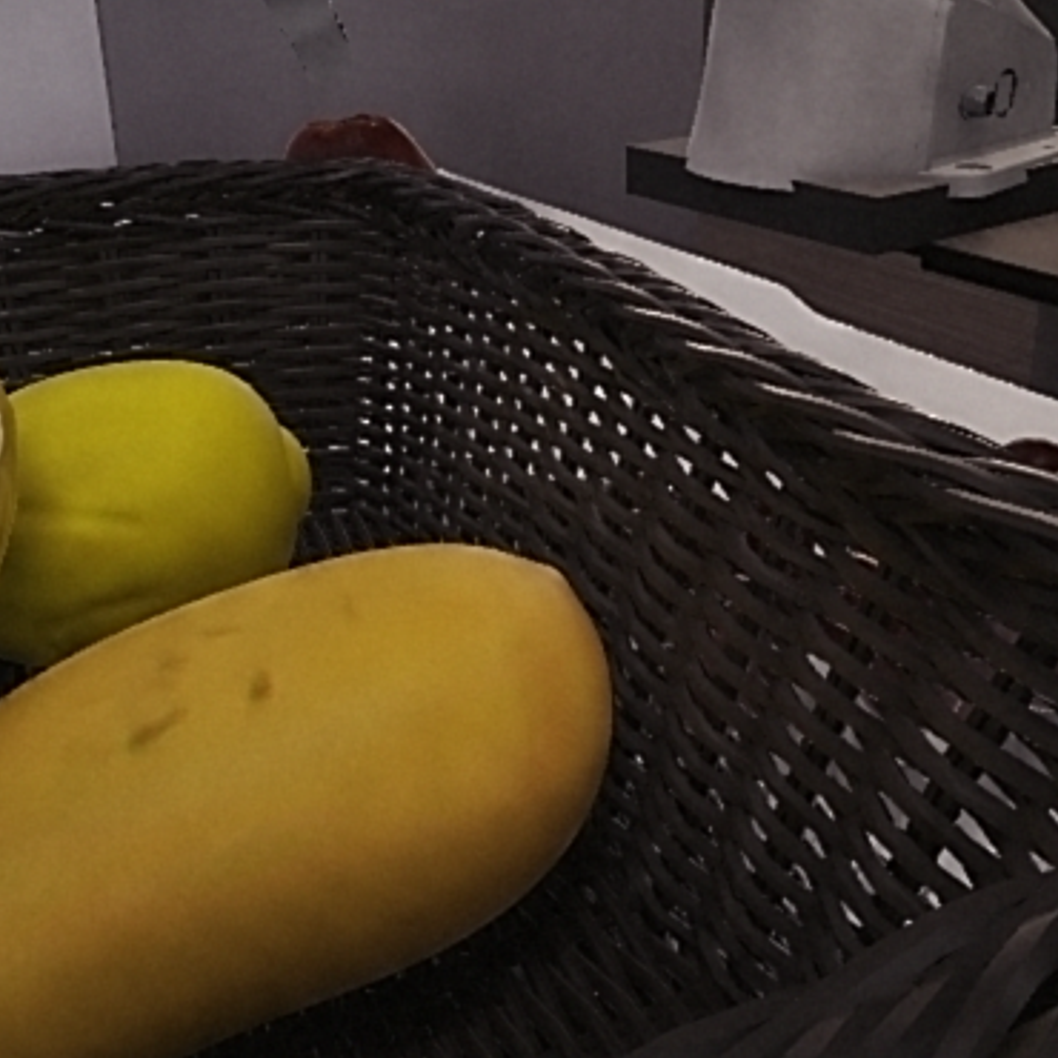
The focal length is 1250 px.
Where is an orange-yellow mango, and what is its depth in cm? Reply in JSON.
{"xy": [410, 796], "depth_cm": 16.0}
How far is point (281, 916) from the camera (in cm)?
15.3
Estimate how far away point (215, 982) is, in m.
0.152
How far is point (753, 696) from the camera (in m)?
0.176
